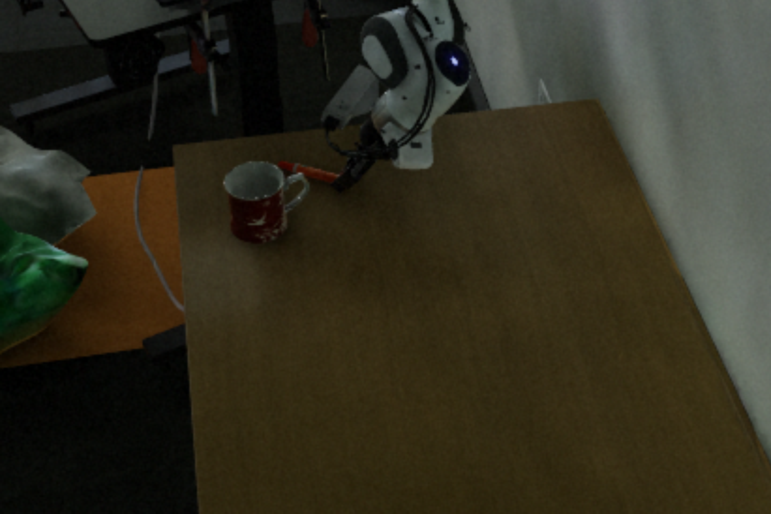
check: width of the red mug < 0.25 m?
Yes.
